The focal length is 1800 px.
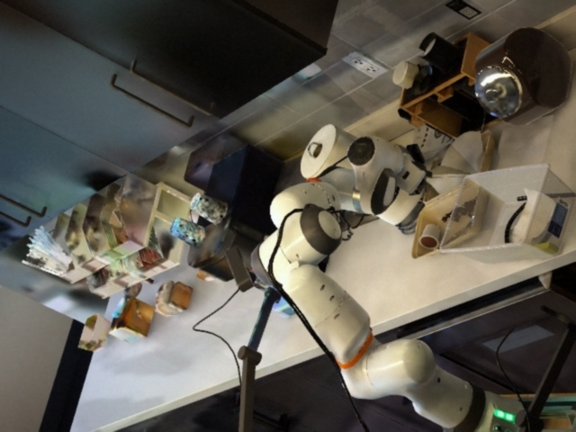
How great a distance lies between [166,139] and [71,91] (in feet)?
0.887

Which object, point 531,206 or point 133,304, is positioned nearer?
point 531,206

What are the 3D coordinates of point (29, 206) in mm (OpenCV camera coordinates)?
(-719, -26, 4998)

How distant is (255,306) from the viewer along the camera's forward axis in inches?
202.39

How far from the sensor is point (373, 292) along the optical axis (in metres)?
4.601

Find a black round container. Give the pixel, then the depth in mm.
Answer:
(422, 75), 4426 mm

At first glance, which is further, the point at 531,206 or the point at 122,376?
the point at 122,376

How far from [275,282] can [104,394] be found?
2.181 m

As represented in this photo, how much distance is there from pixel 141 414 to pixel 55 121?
4.237ft

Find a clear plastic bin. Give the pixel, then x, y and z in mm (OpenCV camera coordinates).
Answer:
(491, 187), at (476, -66, 4203)

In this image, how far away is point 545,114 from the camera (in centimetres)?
427.3

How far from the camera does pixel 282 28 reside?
3.917m

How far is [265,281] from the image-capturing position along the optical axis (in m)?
3.843

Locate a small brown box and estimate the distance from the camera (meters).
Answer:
[173,302], 5.505 meters

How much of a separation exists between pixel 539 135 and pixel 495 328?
0.471m

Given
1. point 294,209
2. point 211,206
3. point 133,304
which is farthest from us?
point 133,304

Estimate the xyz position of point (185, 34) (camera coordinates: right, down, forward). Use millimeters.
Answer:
(-228, -405, 4021)

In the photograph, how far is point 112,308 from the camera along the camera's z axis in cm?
604.8

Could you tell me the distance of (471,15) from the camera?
4298mm

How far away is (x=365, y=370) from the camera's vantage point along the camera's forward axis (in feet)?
12.563

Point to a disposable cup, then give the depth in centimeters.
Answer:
(216, 210), 474.7 centimeters
